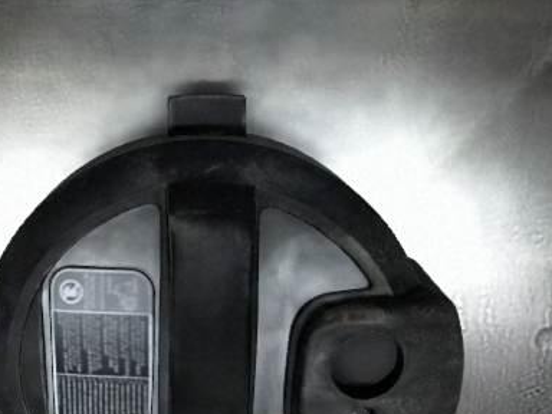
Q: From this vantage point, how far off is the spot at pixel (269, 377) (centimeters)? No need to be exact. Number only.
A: 22
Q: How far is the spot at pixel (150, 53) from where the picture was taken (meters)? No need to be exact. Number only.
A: 0.23
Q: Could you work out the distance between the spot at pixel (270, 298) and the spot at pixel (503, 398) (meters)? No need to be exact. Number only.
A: 0.18
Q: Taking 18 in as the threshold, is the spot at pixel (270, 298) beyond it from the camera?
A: nope
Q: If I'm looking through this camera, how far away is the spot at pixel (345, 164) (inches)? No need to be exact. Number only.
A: 10
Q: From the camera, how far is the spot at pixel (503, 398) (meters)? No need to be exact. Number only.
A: 0.31
